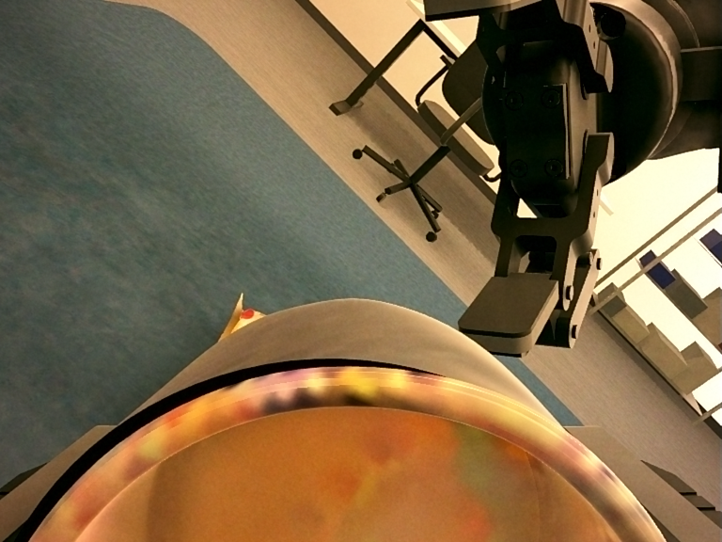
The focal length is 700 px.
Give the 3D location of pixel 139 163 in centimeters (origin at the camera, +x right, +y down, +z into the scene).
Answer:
(-15.4, -7.5, 48.4)

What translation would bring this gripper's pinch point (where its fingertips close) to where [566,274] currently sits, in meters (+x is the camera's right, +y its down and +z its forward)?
(0.070, -0.031, 0.133)

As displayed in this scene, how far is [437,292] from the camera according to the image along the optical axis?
754mm

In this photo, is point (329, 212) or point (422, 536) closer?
point (422, 536)

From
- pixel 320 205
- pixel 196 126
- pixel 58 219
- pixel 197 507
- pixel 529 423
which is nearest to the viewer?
pixel 529 423

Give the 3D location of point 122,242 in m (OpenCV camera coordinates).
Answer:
(-0.139, -0.017, 0.408)

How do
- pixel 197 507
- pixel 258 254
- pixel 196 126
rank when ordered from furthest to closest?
pixel 196 126 > pixel 258 254 > pixel 197 507

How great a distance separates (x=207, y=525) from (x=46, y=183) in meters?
0.352

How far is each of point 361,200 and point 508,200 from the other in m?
0.534

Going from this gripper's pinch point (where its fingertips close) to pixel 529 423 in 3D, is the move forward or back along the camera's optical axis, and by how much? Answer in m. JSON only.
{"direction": "back", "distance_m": 0.047}

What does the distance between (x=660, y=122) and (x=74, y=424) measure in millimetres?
266

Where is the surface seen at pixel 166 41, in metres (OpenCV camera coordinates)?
(-0.190, -0.224, 0.682)

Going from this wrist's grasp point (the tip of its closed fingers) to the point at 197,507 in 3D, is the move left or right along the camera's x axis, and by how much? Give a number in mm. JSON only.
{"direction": "left", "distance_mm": 19}

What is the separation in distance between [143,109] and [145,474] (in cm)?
51.1

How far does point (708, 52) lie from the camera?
0.281 meters

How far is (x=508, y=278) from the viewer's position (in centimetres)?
23.2

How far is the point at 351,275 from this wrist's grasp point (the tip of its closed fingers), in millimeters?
520

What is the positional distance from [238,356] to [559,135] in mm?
193

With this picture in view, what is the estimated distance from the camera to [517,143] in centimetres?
23.6

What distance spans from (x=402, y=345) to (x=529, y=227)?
191 mm

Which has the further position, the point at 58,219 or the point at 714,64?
the point at 58,219

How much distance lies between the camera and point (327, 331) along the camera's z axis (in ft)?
0.211

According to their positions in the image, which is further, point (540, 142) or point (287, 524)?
point (540, 142)

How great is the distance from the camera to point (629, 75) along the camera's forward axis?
0.261 meters

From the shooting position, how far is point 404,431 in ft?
0.290

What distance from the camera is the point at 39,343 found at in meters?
0.312

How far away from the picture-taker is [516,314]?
0.678 ft
